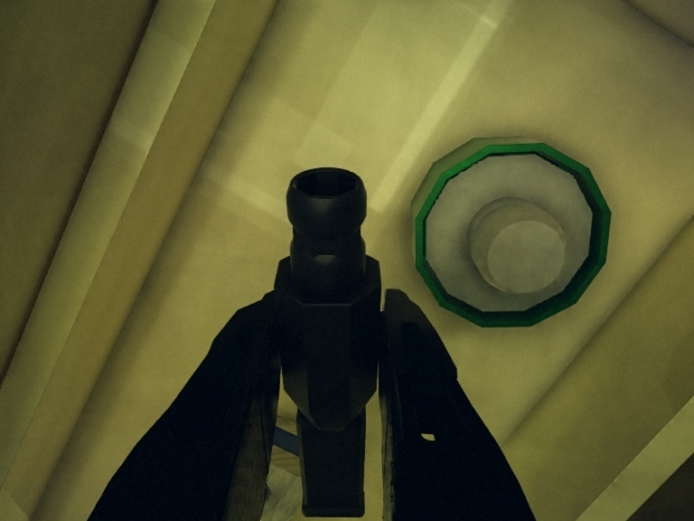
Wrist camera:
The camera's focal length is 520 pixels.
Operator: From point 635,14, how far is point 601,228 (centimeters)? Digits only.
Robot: 7.5
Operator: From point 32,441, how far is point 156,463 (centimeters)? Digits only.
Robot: 15.2
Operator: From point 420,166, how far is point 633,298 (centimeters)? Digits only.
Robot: 9.8
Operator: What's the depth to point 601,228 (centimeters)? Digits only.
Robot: 17.2
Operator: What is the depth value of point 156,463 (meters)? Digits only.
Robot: 0.070
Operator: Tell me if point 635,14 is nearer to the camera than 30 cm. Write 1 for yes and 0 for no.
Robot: 1
